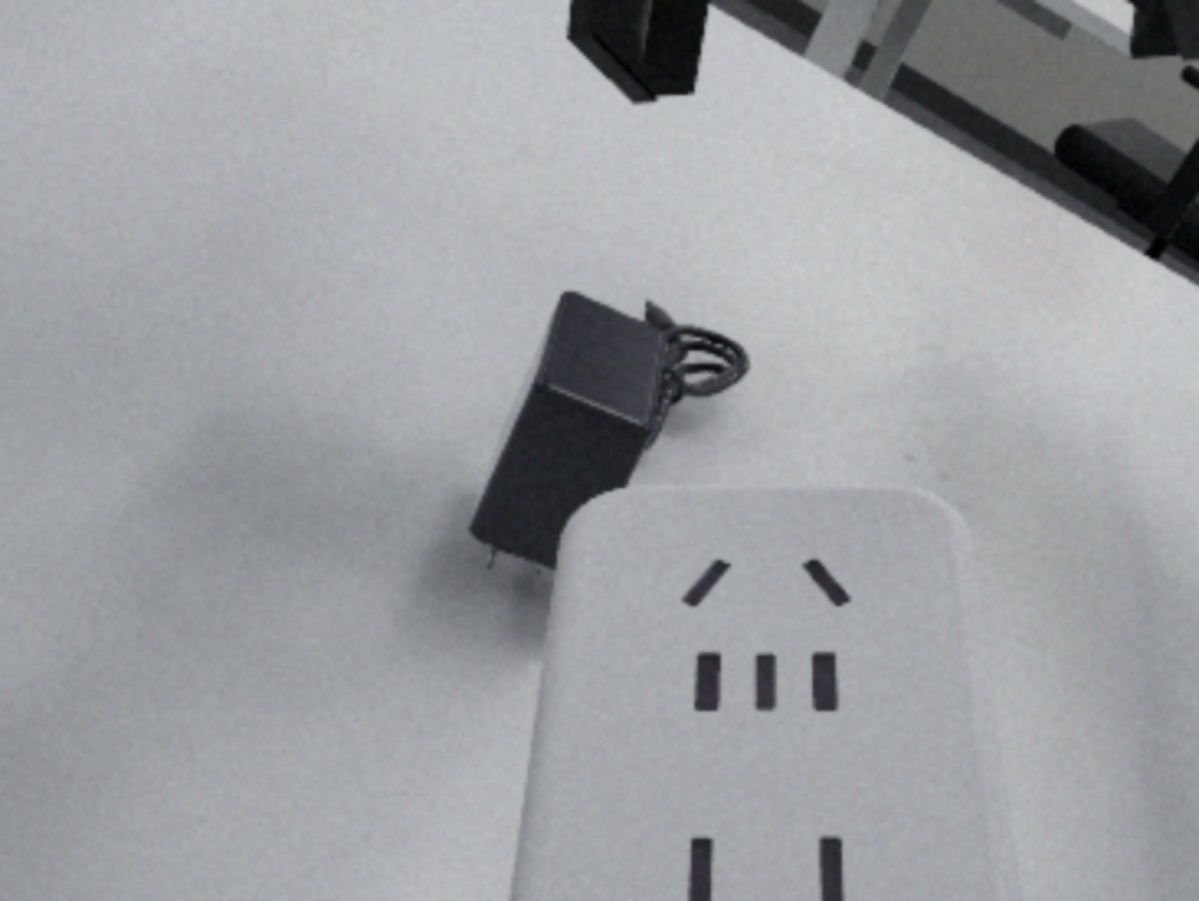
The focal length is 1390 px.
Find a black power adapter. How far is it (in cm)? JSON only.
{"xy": [588, 381], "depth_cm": 32.1}
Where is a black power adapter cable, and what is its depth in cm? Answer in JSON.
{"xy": [679, 345], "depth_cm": 47.6}
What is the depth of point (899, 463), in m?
0.518
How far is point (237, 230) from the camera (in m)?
0.424
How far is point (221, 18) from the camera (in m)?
0.536
